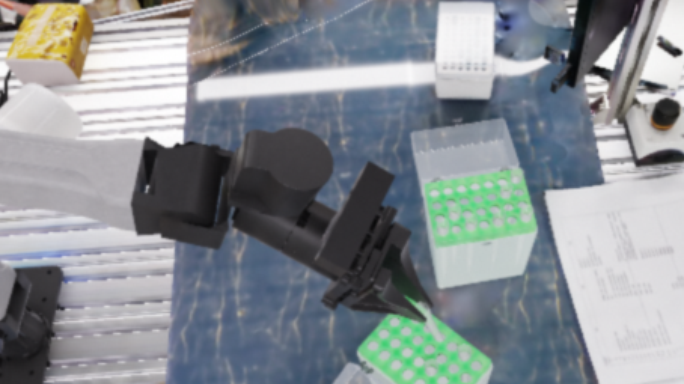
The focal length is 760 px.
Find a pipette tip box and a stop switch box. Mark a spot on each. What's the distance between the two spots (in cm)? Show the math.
Pipette tip box: pixel (473, 161), depth ≈ 99.2 cm
Stop switch box: pixel (663, 145), depth ≈ 103.7 cm
Offset across the image ≈ 26.5 cm
Depth offset = 103.7 - 99.2 = 4.5 cm
Distance = √(offset across the image² + depth offset²) = √(26.5² + 4.5²) = 26.9 cm
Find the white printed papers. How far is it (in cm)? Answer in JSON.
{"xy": [657, 255], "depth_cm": 100.8}
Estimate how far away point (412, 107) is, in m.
1.133
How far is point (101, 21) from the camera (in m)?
1.288
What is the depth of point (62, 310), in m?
1.000
